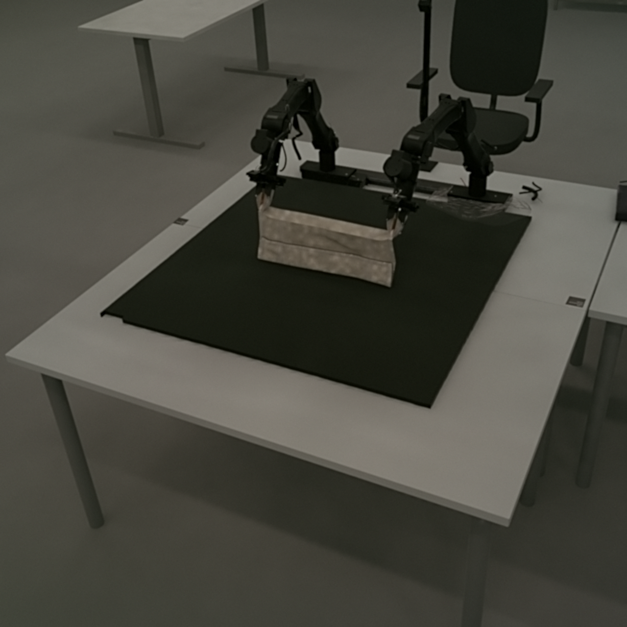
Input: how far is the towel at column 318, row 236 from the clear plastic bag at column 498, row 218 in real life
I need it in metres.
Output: 0.61
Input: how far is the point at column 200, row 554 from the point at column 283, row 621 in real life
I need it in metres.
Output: 0.36
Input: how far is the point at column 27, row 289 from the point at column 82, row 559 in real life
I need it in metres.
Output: 1.72
